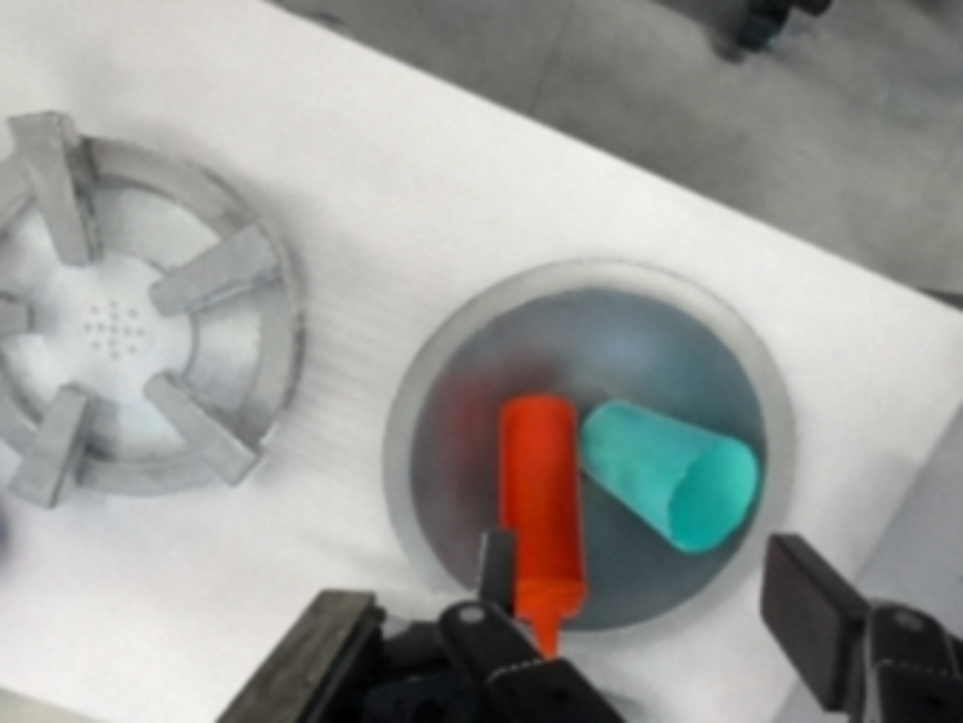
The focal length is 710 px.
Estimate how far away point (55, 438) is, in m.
0.26
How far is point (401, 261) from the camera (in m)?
0.26
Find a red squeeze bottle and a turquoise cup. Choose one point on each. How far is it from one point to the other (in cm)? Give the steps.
Red squeeze bottle: at (547, 544), depth ≈ 28.3 cm
Turquoise cup: at (710, 467), depth ≈ 30.6 cm
Gap in the image plane ≈ 7.8 cm
Depth gap = 30.6 - 28.3 = 2.3 cm
Distance = √(gap in the image plane² + depth gap²) = √(7.8² + 2.3²) = 8.1 cm
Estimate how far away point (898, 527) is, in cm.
28.8
